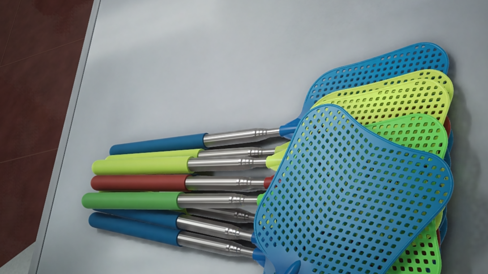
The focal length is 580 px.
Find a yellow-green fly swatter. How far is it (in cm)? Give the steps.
Position in the image: (403, 86)
Opposite edges: (322, 102), (449, 102)
Size in the image = 449 - 322 = 127 px
Physical size ≈ 8.4 cm
Depth = focal length × physical size / size in the image = 580 × 8.4 / 127 = 38.4 cm
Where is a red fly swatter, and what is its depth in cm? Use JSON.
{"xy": [172, 185], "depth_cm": 40.6}
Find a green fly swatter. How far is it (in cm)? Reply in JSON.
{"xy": [91, 201], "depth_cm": 42.7}
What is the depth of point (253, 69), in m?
0.450
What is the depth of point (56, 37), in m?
1.957
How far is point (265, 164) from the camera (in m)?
0.378
